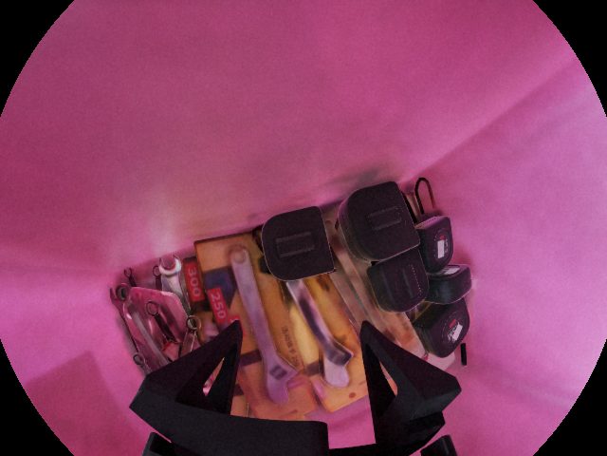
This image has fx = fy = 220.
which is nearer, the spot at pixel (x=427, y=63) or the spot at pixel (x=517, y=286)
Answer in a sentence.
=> The spot at pixel (x=427, y=63) is nearer the lens.
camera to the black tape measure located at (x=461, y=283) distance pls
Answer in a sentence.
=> The black tape measure located at (x=461, y=283) sits about 0.22 metres away.
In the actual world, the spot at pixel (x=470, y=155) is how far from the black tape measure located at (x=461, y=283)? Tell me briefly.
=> 0.15 metres
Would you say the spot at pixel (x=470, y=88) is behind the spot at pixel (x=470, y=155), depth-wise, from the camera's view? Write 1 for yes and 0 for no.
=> 0
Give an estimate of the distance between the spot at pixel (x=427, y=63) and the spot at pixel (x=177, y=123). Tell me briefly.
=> Best guess: 0.10 metres.
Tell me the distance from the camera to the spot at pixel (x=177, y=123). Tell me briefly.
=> Around 0.06 metres.
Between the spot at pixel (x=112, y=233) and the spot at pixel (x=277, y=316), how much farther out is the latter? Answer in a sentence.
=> My estimate is 0.12 metres.
